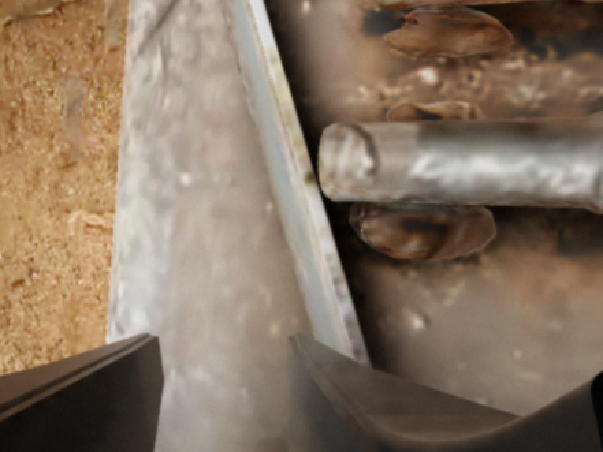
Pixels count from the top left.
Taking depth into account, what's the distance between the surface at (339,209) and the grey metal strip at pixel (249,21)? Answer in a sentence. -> They're about 40 millimetres apart.
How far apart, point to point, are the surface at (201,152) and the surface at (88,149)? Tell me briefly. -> Straight line: 563 millimetres.
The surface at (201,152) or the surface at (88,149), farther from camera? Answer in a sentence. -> The surface at (88,149) is further.
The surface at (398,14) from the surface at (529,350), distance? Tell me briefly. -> roughly 68 millimetres
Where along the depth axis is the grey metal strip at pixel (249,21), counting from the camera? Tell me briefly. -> Approximately 119 millimetres.
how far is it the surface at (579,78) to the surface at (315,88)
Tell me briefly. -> Approximately 48 millimetres.
